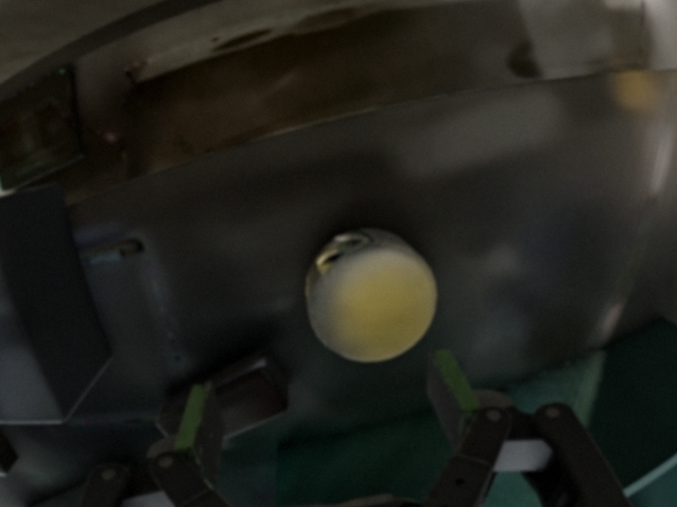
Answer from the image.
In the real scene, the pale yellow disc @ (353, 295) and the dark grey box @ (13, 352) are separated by 0.172 m, point to point.
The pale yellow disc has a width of 0.065 m.
